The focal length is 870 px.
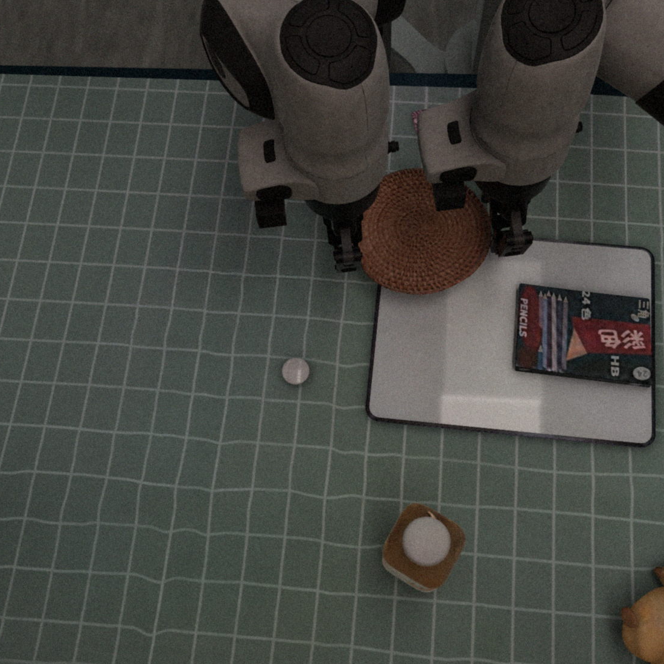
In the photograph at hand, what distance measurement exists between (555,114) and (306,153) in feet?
0.636

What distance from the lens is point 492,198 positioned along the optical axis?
32.72 inches

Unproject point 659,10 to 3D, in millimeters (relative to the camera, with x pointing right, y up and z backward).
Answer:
(239, 234, -635)

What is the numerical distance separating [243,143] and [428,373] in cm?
32.3

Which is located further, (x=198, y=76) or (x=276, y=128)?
(x=198, y=76)

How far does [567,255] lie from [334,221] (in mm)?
299

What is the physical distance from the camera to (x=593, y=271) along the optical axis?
948 millimetres

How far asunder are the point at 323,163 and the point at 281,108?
0.062m

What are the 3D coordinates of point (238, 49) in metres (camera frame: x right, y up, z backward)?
(-0.071, 0.215, -0.655)

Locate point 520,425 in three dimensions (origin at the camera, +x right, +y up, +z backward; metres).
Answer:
(0.194, -0.097, -0.900)

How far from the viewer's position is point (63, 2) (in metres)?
1.985

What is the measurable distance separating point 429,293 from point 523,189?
0.568ft

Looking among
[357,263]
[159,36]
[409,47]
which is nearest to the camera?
[357,263]

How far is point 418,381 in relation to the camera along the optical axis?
0.920m

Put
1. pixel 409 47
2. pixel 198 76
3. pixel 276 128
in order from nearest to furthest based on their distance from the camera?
pixel 276 128 < pixel 198 76 < pixel 409 47

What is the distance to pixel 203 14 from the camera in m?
0.675

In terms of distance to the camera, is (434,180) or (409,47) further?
(409,47)

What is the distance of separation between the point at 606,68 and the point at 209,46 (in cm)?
31.2

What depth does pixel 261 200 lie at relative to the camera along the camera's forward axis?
2.480 feet

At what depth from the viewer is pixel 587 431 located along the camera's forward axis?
0.895 meters

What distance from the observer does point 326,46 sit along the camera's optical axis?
1.978 ft

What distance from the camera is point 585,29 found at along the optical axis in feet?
1.957

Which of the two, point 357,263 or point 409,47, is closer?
point 357,263
